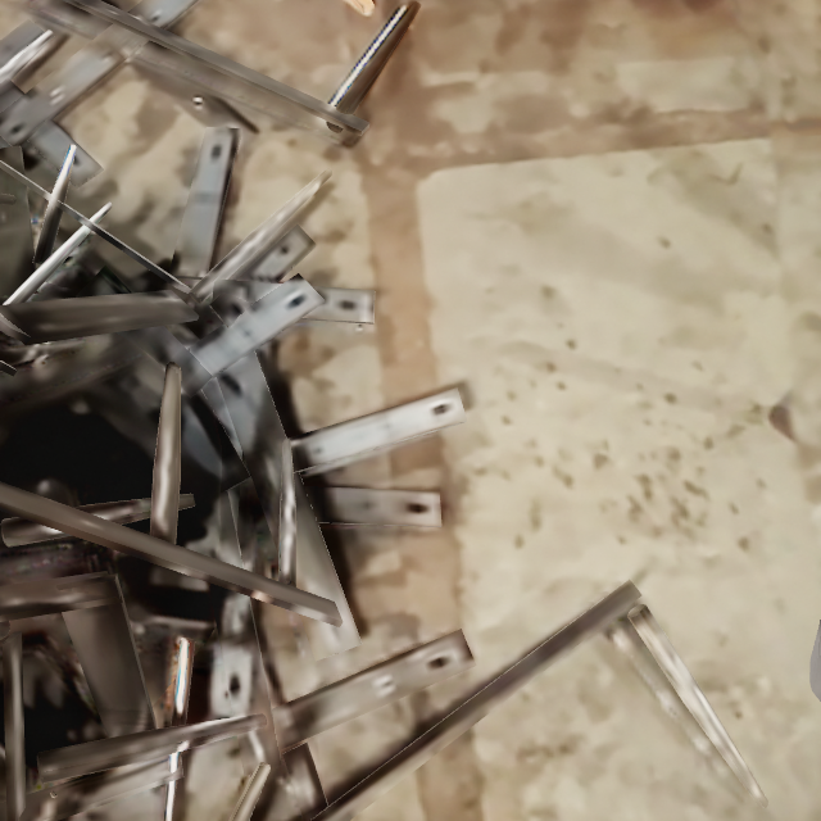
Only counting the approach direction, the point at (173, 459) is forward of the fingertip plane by 36.3 cm.
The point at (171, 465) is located 39.9 cm from the end effector's fingertips.
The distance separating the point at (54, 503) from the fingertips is 40.1 cm.
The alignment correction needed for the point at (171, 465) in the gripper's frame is 12.1 cm left and 11.5 cm down.
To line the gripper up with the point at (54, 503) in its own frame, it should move 17.4 cm left and 12.7 cm down.
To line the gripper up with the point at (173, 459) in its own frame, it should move 12.0 cm left and 11.3 cm down.
